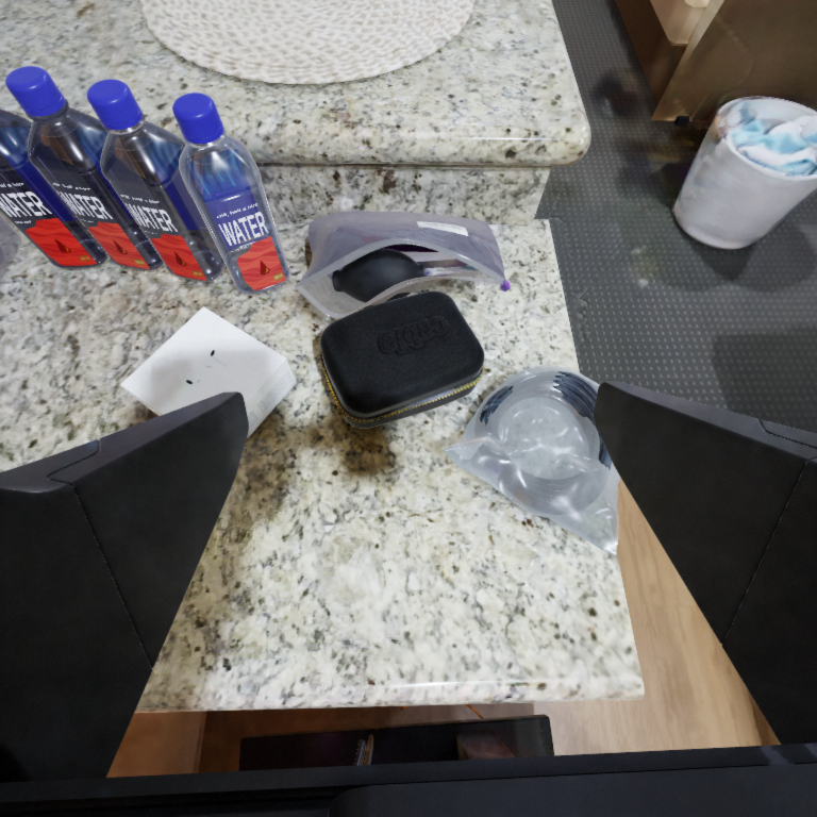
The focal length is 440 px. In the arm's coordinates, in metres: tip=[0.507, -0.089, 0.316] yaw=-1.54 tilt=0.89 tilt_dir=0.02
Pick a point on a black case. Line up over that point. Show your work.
Black case: pixel (379, 374)
Where the gripper would land: (404, 549)
Gap right in the image ≈ -0.018 m
Gap up in the image ≈ 0.133 m
Image right, in the arm's axes = (cos(yaw), sin(yaw)) = (cos(-1.54), sin(-1.54)) = (0.031, -1.000)
Image up, in the arm's axes = (-sin(yaw), cos(yaw)) = (1.000, 0.031)
Move = gap right × image right + gap up × image up = -0.018 × (0.031, -1.000) + 0.133 × (1.000, 0.031) = (0.132, 0.022) m
New position = tip + move = (0.507, -0.089) + (0.132, 0.022) = (0.639, -0.067) m
Distance to move = √(0.132² + 0.022²) = 0.134 m
Lined up before the move (within 0.02 m)? 0.134 ≥ 0.02, so no
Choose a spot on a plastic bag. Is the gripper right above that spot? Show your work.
Plastic bag: pixel (439, 234)
Where the gripper would land: (404, 549)
Gap right in the image ≈ 0.039 m
Gap up in the image ≈ 0.266 m
Image right, in the arm's axes = (cos(yaw), sin(yaw)) = (cos(-1.54), sin(-1.54)) = (0.031, -1.000)
Image up, in the arm's axes = (-sin(yaw), cos(yaw)) = (1.000, 0.031)
Move = gap right × image right + gap up × image up = 0.039 × (0.031, -1.000) + 0.266 × (1.000, 0.031) = (0.267, -0.031) m
New position = tip + move = (0.507, -0.089) + (0.267, -0.031) = (0.774, -0.120) m
Distance to move = √(0.267² + (-0.031)²) = 0.269 m
Lined up (within 0.02 m)? 0.269 ≥ 0.02, so no
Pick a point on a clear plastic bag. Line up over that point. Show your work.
Clear plastic bag: pixel (542, 462)
Where the gripper would land: (404, 549)
Gap right in the image ≈ 0.116 m
Gap up in the image ≈ 0.061 m
Image right, in the arm's axes = (cos(yaw), sin(yaw)) = (cos(-1.54), sin(-1.54)) = (0.031, -1.000)
Image up, in the arm's axes = (-sin(yaw), cos(yaw)) = (1.000, 0.031)
Move = gap right × image right + gap up × image up = 0.116 × (0.031, -1.000) + 0.061 × (1.000, 0.031) = (0.065, -0.114) m
New position = tip + move = (0.507, -0.089) + (0.065, -0.114) = (0.572, -0.203) m
Distance to move = √(0.065² + (-0.114)²) = 0.131 m
Lined up before the move (within 0.02 m)? 0.131 ≥ 0.02, so no
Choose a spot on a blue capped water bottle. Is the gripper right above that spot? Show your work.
Blue capped water bottle: pixel (249, 263)
Where the gripper would land: (404, 549)
Gap right in the image ≈ -0.143 m
Gap up in the image ≈ 0.265 m
Image right, in the arm's axes = (cos(yaw), sin(yaw)) = (cos(-1.54), sin(-1.54)) = (0.031, -1.000)
Image up, in the arm's axes = (-sin(yaw), cos(yaw)) = (1.000, 0.031)
Move = gap right × image right + gap up × image up = -0.143 × (0.031, -1.000) + 0.265 × (1.000, 0.031) = (0.261, 0.151) m
New position = tip + move = (0.507, -0.089) + (0.261, 0.151) = (0.768, 0.062) m
Distance to move = √(0.261² + 0.151²) = 0.302 m
Lined up (within 0.02 m)? 0.302 ≥ 0.02, so no
